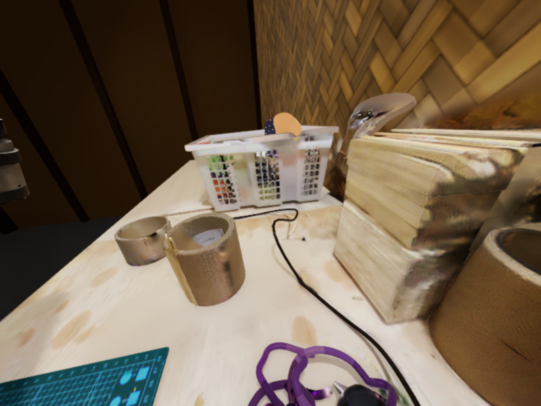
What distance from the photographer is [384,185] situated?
7.16 inches

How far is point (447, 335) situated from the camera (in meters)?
0.166

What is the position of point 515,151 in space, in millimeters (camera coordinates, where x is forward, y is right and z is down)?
(126, 179, -37)

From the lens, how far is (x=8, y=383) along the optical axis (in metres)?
0.172

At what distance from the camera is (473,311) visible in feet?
0.474

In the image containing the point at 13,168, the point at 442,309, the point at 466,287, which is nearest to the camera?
the point at 466,287

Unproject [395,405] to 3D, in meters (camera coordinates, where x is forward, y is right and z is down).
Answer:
(0.127, 0.092, 0.149)

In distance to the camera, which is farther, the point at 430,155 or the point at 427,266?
the point at 427,266

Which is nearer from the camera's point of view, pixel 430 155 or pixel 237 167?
pixel 430 155

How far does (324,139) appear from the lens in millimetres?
437

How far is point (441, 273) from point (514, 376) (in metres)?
0.075

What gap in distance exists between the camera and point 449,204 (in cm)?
14.3

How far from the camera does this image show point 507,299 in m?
0.123

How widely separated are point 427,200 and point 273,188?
357 millimetres

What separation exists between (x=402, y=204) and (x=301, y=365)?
0.548 ft

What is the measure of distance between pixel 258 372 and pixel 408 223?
19.2 centimetres

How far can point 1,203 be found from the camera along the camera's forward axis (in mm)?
230

